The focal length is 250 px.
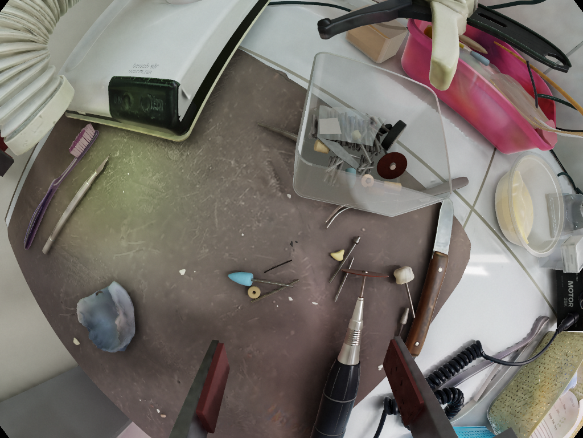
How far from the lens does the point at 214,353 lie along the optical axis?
4.01 inches

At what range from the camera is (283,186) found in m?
0.20

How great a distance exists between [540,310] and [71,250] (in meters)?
0.56

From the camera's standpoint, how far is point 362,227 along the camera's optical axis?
0.624ft

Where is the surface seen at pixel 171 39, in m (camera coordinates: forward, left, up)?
(0.141, 0.094, 0.141)

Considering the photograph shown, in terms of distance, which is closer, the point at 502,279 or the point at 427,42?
the point at 427,42

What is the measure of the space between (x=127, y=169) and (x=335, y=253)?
8.17 inches

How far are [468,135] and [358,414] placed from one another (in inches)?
11.78

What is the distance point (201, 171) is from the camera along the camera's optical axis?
197mm

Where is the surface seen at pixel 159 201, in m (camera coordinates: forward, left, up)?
(0.195, 0.117, 0.015)

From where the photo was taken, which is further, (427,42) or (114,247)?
(114,247)

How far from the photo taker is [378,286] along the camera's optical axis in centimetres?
18.5

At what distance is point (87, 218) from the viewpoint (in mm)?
195

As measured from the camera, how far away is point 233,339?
182 mm

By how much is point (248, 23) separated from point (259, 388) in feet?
1.09

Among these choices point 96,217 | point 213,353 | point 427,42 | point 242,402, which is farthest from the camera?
point 96,217

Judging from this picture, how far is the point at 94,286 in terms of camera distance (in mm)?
187
